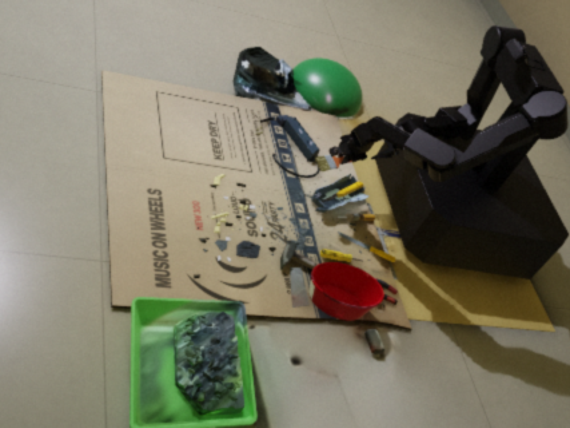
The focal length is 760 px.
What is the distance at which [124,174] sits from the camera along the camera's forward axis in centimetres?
250.0

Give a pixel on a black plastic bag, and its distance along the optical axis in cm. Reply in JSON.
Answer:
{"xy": [267, 74], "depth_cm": 323.9}

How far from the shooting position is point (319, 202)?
9.030ft

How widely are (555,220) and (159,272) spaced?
1538mm

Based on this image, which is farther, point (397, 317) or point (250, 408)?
point (397, 317)

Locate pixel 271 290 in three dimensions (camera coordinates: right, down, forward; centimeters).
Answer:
(-4.2, 24.3, 239.2)

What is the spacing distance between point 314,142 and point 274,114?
0.741 feet

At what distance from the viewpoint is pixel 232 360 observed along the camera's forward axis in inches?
82.98

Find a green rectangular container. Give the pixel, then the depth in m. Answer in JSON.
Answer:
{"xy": [192, 385], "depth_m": 2.020}

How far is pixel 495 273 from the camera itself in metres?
2.851

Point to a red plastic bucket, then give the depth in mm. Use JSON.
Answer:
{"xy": [357, 298], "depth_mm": 2506}

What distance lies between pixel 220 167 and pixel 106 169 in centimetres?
42.3

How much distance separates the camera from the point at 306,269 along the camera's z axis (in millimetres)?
2518

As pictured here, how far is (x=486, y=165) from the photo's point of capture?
9.234 ft

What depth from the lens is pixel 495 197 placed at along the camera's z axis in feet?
9.273

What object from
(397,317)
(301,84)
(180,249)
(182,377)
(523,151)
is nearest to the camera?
(182,377)

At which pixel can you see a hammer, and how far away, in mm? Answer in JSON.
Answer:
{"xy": [286, 256], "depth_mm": 2476}

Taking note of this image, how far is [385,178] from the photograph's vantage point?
116.94 inches

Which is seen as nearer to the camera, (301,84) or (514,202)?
(514,202)

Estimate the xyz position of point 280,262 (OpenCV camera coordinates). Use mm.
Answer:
(-13, 160, 2479)

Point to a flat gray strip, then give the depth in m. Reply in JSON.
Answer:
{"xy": [299, 298], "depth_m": 2.410}

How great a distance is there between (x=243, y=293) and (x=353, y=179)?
2.630 feet
